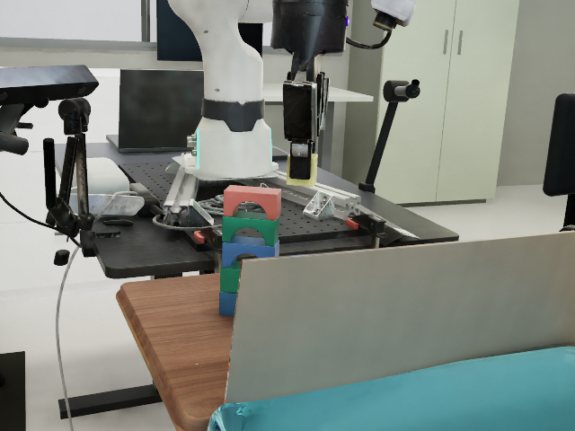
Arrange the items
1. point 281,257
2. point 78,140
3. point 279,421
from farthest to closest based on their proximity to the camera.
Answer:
1. point 78,140
2. point 279,421
3. point 281,257

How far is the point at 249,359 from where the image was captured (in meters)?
0.547

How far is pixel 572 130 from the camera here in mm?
2028

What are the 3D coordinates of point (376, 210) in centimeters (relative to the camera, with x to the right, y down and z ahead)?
(17.2, -0.9, 132.2)

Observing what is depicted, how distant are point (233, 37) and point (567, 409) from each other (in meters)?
0.831

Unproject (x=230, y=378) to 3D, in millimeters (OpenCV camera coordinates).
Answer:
(-46, 130, 550)

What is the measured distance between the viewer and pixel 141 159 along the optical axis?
1.692m

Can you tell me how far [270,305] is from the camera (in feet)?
1.732

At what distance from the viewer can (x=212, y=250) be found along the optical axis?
104.9 centimetres

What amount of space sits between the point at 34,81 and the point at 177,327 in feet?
1.100

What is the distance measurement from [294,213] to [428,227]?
23.9 cm

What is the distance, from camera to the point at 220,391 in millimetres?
629

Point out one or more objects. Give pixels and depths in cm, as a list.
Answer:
- red arch block (231, 203): 76.0 cm
- blue arch block (259, 251): 76.6 cm
- cardboard backdrop (282, 334): 54.6 cm
- green arch block (261, 221): 75.7 cm

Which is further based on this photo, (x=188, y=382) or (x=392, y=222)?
(x=392, y=222)

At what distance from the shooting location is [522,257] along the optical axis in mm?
604

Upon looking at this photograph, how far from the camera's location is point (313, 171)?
0.700m

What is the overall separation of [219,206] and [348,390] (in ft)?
2.129

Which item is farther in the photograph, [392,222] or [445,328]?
[392,222]
